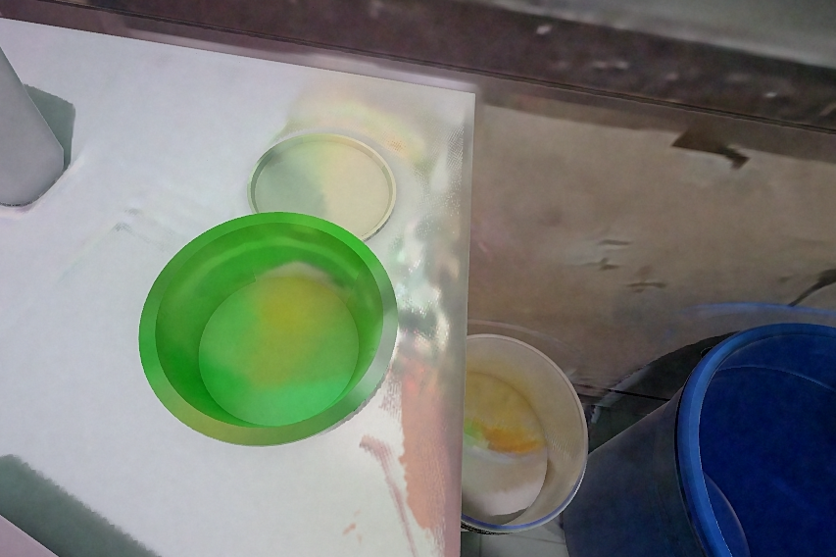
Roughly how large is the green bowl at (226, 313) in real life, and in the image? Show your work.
True size ≈ 15.1 cm
Edge pixels: (150, 388), (385, 270)
Apparent size = √((385 - 150)² + (388 - 270)²) = 263 px
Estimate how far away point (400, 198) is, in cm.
46.0
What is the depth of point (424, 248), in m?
0.43
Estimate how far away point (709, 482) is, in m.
1.17
